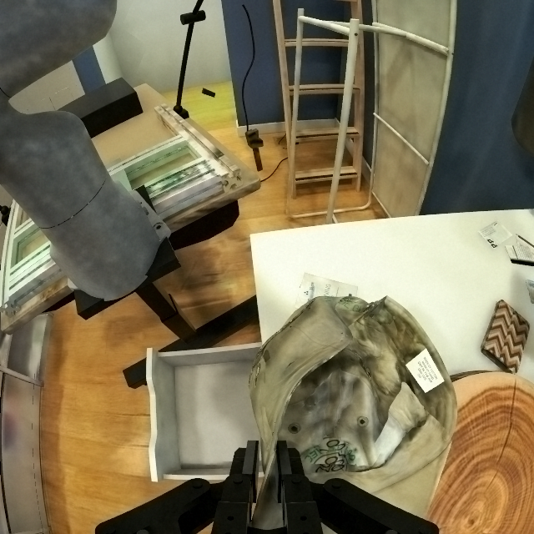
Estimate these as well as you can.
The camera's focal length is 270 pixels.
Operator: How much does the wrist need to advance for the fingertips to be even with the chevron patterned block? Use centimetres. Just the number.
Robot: 14.9
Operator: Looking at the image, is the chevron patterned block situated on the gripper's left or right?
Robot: right
